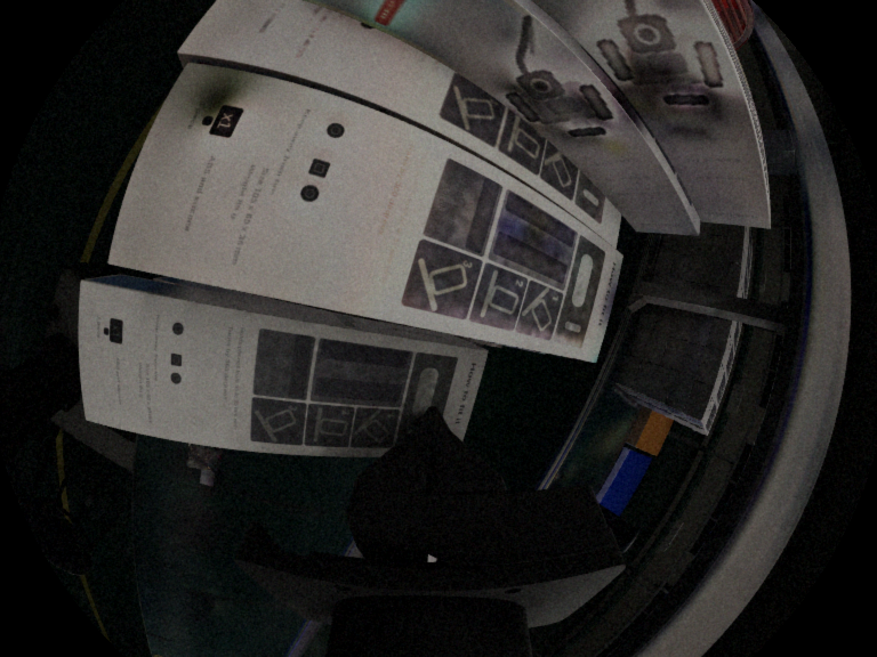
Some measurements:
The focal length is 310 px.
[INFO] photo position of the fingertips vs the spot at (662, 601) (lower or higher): higher
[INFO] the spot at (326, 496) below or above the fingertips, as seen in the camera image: below
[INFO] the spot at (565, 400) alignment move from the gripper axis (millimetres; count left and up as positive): -222, -213
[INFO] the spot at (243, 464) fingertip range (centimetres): 24.7
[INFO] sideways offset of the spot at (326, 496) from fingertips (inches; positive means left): 5.1
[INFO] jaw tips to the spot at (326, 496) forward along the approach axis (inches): 3.2
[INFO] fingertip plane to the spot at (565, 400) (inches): 11.0
